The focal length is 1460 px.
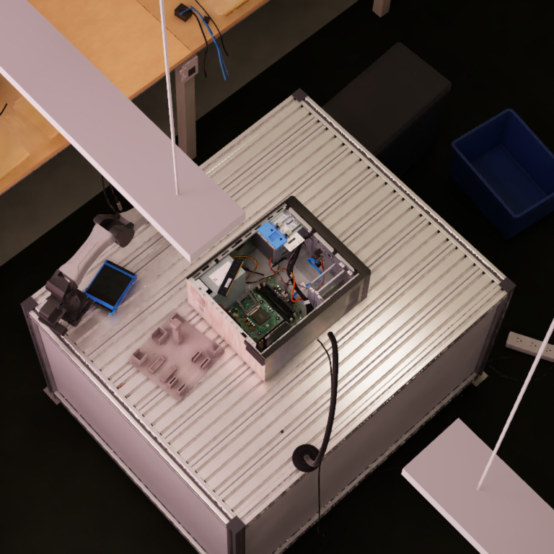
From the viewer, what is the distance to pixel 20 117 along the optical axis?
4.916 metres

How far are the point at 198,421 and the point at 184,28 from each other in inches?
58.72

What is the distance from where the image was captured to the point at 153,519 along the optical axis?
5.075 m

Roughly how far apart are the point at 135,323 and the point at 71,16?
1.241 m

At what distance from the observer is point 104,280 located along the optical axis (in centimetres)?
454.9

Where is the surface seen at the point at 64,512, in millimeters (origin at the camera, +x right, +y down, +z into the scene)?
(-737, 817, 5075)

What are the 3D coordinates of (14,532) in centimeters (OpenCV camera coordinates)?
(-90.2, 88.0, 503.6)

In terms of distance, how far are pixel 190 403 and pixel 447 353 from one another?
858mm

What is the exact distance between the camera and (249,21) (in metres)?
6.055

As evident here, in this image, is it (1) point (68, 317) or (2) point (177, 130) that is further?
(2) point (177, 130)

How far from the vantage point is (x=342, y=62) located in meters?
5.977

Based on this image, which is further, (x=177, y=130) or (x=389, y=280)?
(x=177, y=130)

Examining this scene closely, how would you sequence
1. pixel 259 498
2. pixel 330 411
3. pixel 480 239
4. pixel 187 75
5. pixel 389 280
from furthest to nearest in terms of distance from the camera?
pixel 480 239 > pixel 187 75 > pixel 389 280 > pixel 259 498 > pixel 330 411

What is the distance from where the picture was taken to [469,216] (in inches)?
223.14

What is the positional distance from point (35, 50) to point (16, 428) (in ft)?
9.240

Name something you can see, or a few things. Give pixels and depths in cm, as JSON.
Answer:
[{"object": "power strip", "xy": [534, 344], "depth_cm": 539.0}, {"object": "graphics card", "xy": [263, 340], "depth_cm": 443.8}, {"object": "memory module", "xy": [224, 286], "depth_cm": 440.0}, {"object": "blue crate", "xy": [510, 191], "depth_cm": 571.9}, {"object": "parts holder tray", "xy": [164, 359], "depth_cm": 444.8}, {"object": "hard drive", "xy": [119, 282], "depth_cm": 454.6}]

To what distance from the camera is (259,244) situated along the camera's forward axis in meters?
4.534

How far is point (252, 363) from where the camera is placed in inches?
174.06
